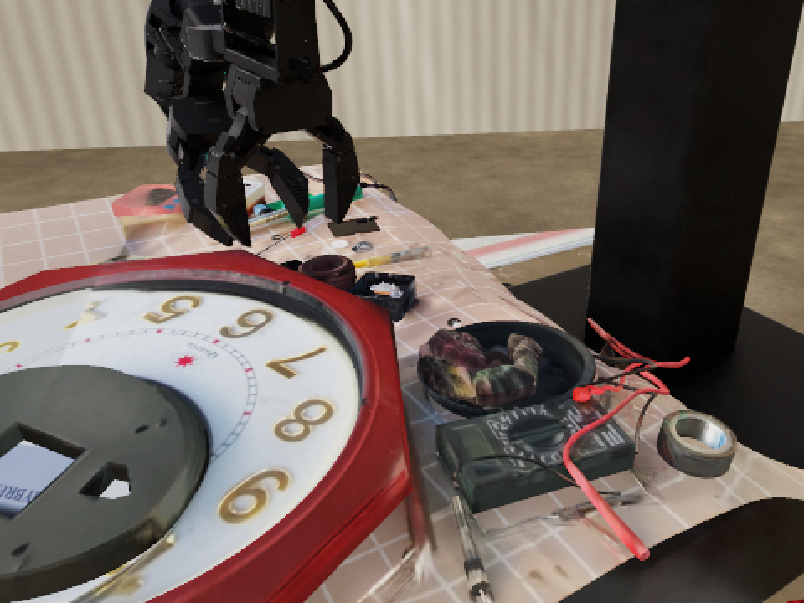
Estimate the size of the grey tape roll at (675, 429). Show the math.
True size ≈ 5.5 cm
Opposite edges: (659, 432), (733, 456)
Size in the image = √((733 − 659)² + (456 − 432)²) = 78 px
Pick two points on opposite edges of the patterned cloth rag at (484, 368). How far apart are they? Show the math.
True size ≈ 9.7 cm
Opposite edges: (420, 364), (537, 372)
Size in the image = √((537 − 420)² + (372 − 364)²) = 117 px
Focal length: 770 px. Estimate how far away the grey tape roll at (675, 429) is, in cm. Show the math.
Distance = focal length × true size / size in the image = 770 × 5.5 / 78 = 54.3 cm
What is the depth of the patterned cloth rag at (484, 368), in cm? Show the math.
Distance = focal length × true size / size in the image = 770 × 9.7 / 117 = 63.8 cm
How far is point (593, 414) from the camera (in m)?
0.57
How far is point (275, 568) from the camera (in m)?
0.41
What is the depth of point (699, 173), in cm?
91.7
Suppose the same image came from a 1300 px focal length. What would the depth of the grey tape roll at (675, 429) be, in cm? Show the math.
Distance = focal length × true size / size in the image = 1300 × 5.5 / 78 = 91.7 cm
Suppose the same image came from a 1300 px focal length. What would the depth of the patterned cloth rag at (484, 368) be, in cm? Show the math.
Distance = focal length × true size / size in the image = 1300 × 9.7 / 117 = 107.8 cm
